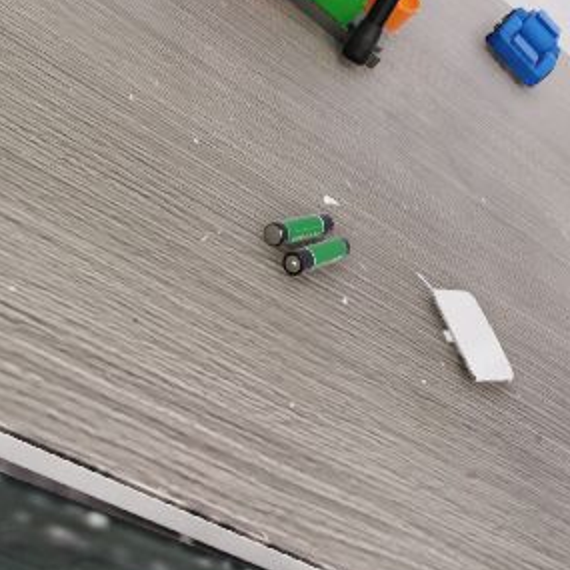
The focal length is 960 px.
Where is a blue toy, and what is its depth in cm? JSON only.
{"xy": [523, 33], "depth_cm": 83.5}
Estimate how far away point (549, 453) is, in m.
0.455
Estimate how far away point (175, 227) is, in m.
0.371
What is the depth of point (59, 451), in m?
0.270
